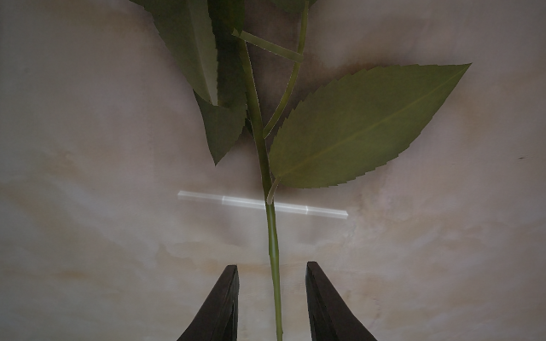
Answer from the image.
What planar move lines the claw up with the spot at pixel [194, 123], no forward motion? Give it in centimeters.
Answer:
left 2.9 centimetres / up 6.8 centimetres
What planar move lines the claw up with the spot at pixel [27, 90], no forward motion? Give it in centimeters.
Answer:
left 8.5 centimetres / up 8.0 centimetres
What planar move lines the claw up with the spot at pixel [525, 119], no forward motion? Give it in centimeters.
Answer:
right 9.7 centimetres / up 6.9 centimetres
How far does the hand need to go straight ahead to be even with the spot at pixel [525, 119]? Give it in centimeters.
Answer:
1.2 centimetres
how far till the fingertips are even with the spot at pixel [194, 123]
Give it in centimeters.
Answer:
1.4 centimetres
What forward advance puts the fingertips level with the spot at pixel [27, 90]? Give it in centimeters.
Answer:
1.4 centimetres
